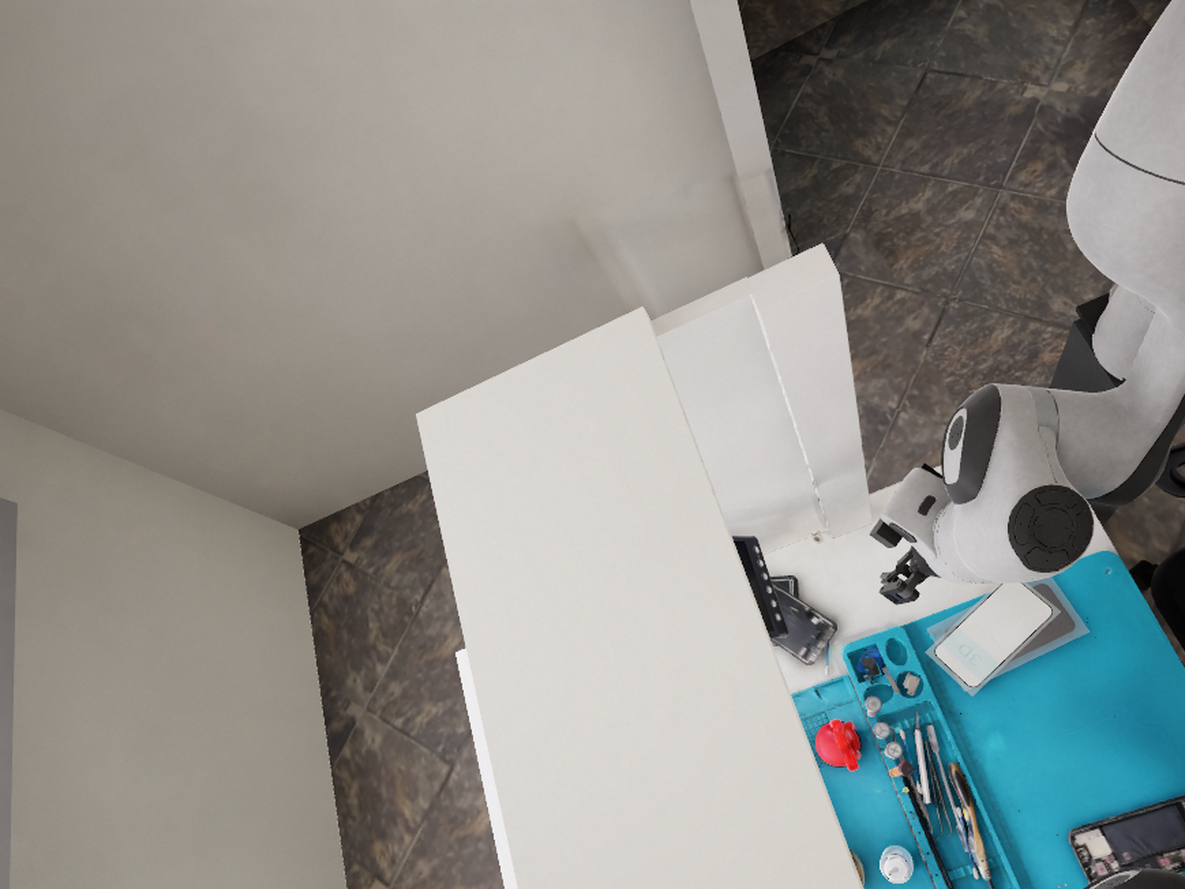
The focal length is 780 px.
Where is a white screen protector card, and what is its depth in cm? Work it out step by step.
Position in the image: (979, 648)
Endpoints: (948, 674), (1036, 590)
Size in the image = √((1036 - 948)² + (674 - 590)²) = 122 px
Actual size ≈ 15.5 cm
Depth = focal length × actual size / size in the image = 780 × 15.5 / 122 = 99.1 cm
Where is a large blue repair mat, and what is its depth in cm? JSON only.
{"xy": [1121, 705], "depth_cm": 93.2}
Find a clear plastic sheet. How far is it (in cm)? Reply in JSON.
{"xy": [1060, 627], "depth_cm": 96.9}
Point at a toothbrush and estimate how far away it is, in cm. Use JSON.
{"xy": [968, 809], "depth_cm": 93.8}
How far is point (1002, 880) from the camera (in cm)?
91.7
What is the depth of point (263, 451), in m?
2.03
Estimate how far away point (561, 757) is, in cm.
48.6
